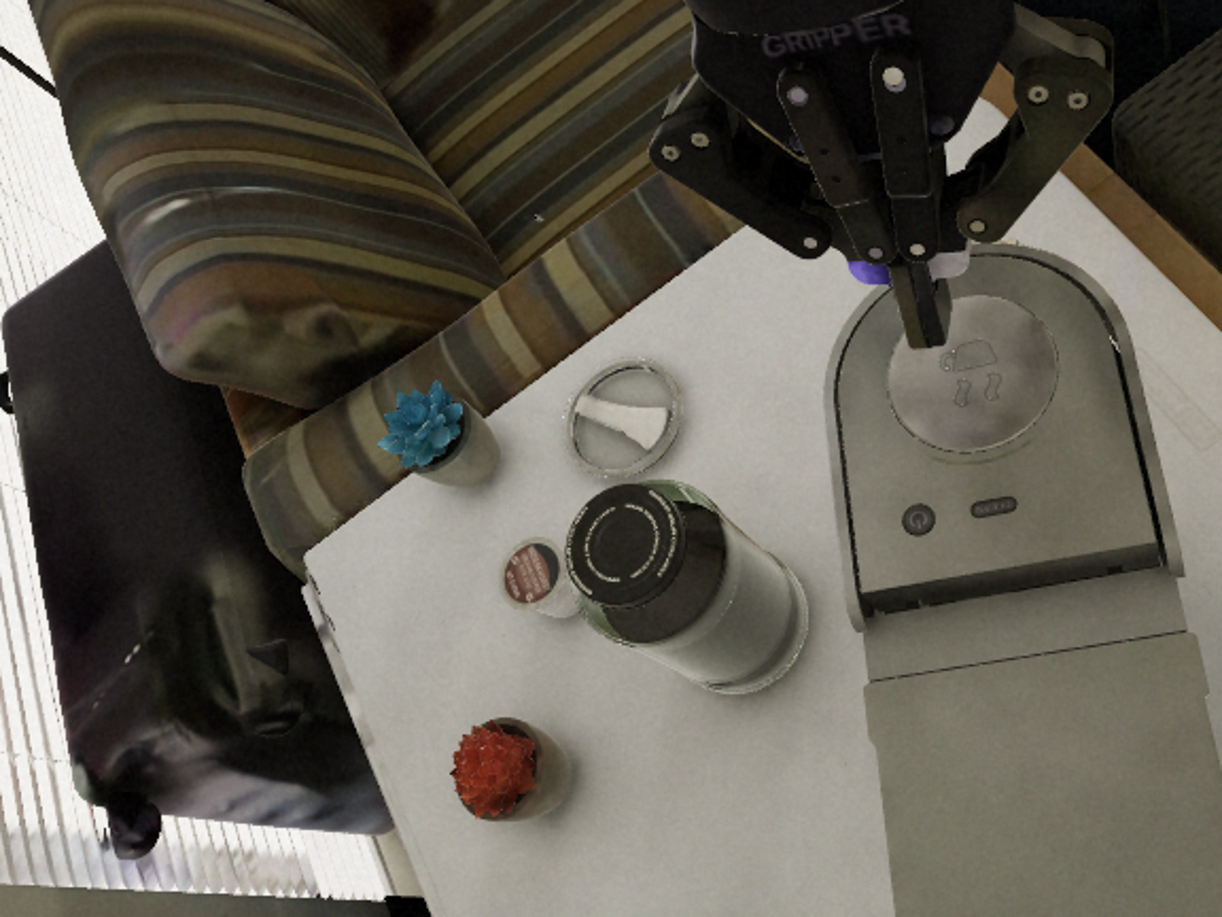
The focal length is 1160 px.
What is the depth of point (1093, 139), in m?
1.573
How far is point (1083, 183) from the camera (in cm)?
82.1
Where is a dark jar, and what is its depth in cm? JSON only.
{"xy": [716, 591], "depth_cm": 59.2}
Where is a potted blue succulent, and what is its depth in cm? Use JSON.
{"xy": [431, 438], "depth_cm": 79.4}
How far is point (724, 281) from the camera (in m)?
0.842
